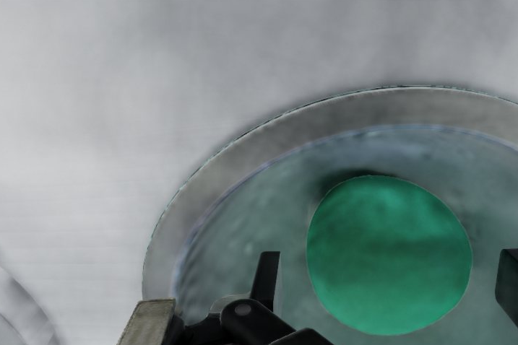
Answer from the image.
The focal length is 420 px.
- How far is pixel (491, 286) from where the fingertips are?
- 5.9 cm
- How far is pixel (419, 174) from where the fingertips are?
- 4.4 cm
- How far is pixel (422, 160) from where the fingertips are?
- 4.6 cm
